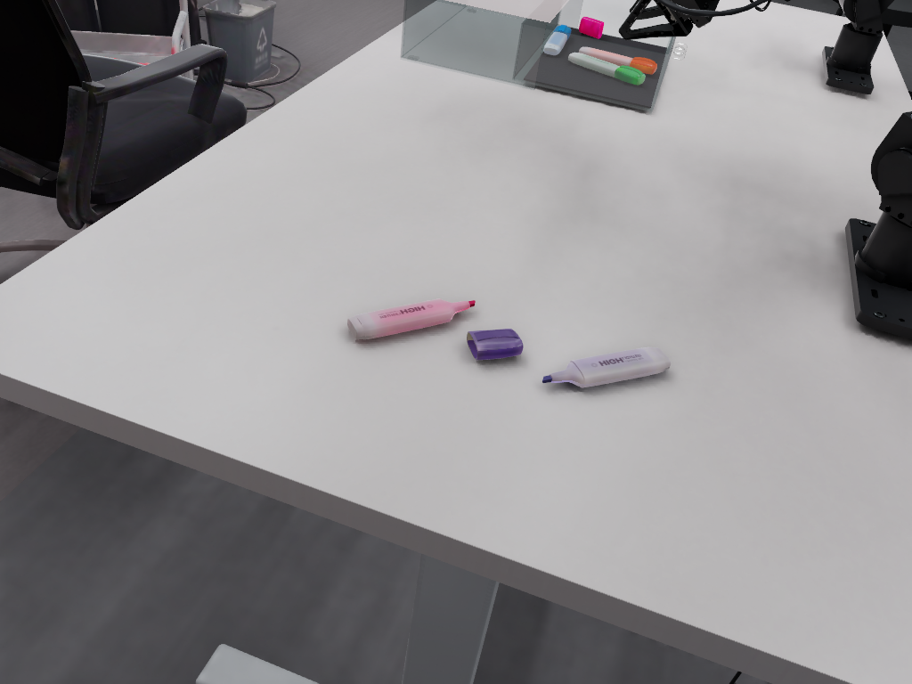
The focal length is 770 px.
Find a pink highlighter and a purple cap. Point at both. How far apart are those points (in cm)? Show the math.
Pink highlighter: pixel (431, 313), depth: about 61.2 cm
Purple cap: pixel (479, 340), depth: about 58.5 cm
Difference in the image plane: about 4.3 cm
Depth difference = 61.2 - 58.5 = 2.7 cm
Straight-line distance = sqrt(difference in the image plane^2 + depth difference^2) = sqrt(4.3^2 + 2.7^2) = 5.1 cm
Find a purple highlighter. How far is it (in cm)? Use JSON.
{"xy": [657, 362], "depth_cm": 59.7}
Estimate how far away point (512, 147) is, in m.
0.909
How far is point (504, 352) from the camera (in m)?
0.589
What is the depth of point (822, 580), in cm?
46.8
